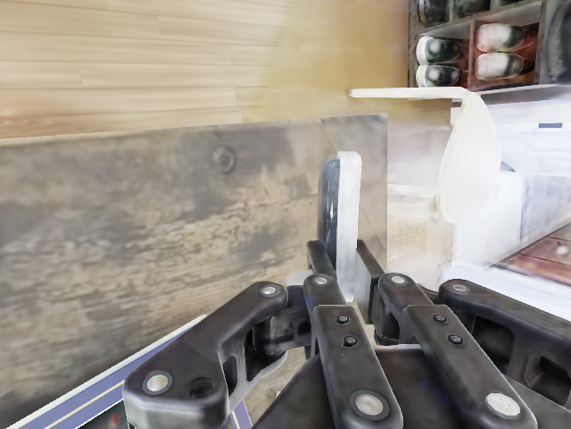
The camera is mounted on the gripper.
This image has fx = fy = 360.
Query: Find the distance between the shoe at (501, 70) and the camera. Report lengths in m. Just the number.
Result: 1.296
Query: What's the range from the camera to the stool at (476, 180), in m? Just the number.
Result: 0.992
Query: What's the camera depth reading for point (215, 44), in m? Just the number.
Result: 0.977
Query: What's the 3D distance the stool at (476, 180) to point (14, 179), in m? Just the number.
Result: 1.051
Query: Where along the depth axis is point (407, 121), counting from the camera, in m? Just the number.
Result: 1.538
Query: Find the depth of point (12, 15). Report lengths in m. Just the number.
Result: 0.703
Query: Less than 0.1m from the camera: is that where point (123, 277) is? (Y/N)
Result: N
